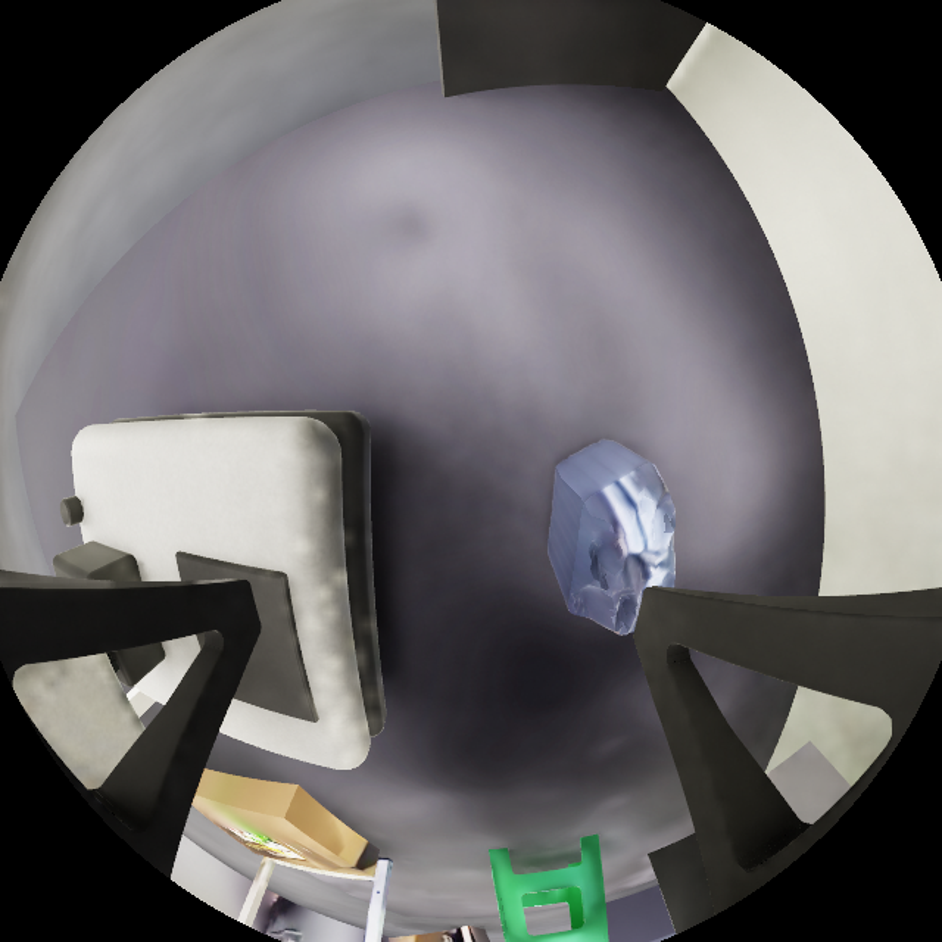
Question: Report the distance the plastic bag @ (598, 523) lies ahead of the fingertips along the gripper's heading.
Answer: 243 mm

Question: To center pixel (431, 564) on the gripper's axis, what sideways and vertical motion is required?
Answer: 50 mm left / 172 mm down

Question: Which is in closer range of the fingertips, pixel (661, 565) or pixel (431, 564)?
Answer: Pixel (661, 565)

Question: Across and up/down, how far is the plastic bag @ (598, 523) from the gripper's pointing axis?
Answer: 129 mm right / 59 mm down

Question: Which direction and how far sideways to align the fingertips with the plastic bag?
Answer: 129 mm right

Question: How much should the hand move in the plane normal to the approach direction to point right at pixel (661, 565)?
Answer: 202 mm right / 105 mm down

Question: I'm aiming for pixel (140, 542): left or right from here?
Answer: Left

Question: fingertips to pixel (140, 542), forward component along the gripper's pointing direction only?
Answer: 195 mm

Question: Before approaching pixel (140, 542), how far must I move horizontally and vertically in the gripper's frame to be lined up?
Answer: 383 mm left / 86 mm down

